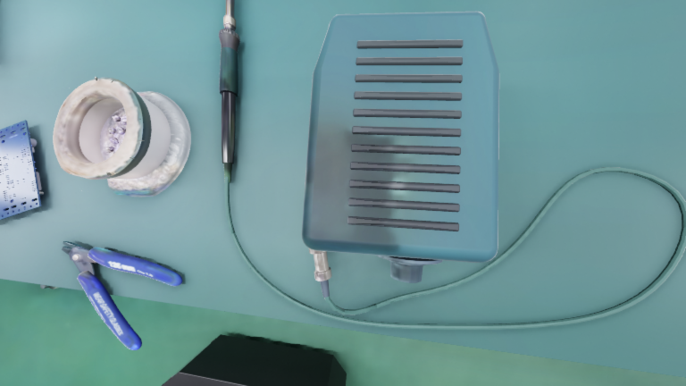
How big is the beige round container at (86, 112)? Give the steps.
Physical span ~ 9.3 cm
Opposite edges: (111, 77), (111, 178)
Span in the image = 178 - 77 = 101 px
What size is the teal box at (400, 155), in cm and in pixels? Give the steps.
Physical span ~ 17.6 cm
Opposite edges: (399, 281), (402, 12)
Span in the image = sqrt((402 - 399)**2 + (281 - 12)**2) = 269 px
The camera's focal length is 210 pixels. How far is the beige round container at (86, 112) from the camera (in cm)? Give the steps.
Distance from the camera = focal length * physical span / span in the image = 210 * 9.3 / 101 = 19.3 cm
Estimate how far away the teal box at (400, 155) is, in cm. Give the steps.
Distance from the camera = focal length * physical span / span in the image = 210 * 17.6 / 269 = 13.7 cm
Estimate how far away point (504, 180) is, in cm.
20.7
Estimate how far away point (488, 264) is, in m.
0.203
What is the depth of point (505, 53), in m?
0.216
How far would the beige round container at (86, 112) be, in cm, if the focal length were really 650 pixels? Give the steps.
Distance from the camera = focal length * physical span / span in the image = 650 * 9.3 / 101 = 59.9 cm
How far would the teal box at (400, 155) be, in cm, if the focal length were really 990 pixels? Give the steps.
Distance from the camera = focal length * physical span / span in the image = 990 * 17.6 / 269 = 64.8 cm
